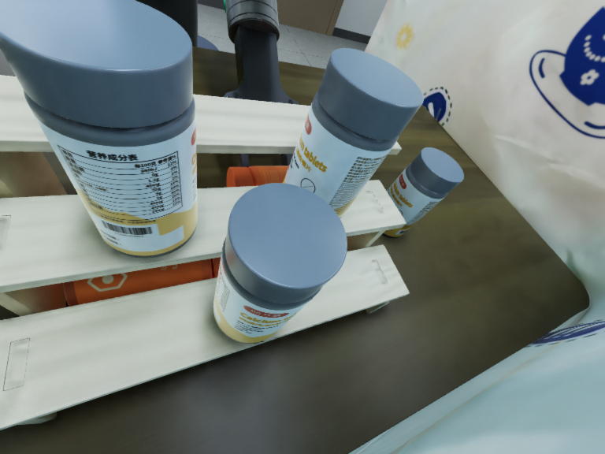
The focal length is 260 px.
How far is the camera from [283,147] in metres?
0.186

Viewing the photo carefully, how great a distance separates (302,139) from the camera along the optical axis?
0.152 meters

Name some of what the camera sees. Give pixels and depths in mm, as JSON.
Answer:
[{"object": "grey capped bottle", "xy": [242, 325], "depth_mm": 142}]

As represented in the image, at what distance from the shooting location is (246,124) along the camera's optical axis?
186mm

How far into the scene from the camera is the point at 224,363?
205mm

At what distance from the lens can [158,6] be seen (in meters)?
0.432

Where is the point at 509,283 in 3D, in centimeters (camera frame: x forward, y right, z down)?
(36.2, 29.0, 7.9)

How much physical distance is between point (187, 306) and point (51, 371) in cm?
7.2

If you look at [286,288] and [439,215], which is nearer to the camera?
[286,288]

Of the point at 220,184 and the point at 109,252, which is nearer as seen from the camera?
the point at 109,252

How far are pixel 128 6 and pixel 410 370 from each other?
0.313 meters

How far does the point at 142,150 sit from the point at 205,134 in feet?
0.273

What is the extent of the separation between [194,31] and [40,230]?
525mm

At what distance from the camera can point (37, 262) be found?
0.133 meters

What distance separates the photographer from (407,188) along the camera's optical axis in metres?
0.282

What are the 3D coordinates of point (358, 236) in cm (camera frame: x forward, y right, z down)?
(26.6, 5.7, 1.0)

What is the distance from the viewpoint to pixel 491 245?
399mm

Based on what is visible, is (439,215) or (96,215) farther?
(439,215)
